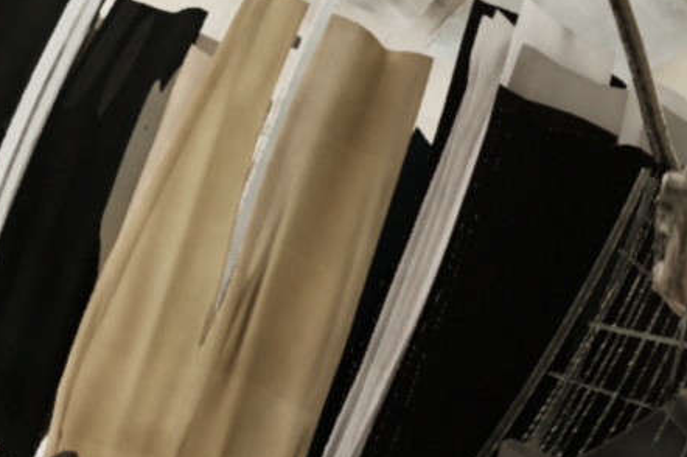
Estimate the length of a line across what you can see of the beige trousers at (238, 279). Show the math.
Real size ≈ 33.6 cm
Edge pixels: (118, 238), (352, 319)
Size in pixels = √((352 − 118)² + (319 − 238)²) = 248 px
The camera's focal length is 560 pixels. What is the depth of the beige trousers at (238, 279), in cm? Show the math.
Depth = focal length × real size / size in pixels = 560 × 33.6 / 248 = 75.9 cm
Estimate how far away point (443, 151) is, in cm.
81.7
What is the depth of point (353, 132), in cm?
78.1
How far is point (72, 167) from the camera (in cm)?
92.8
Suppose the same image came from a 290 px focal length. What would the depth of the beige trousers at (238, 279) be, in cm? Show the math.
Depth = focal length × real size / size in pixels = 290 × 33.6 / 248 = 39.3 cm
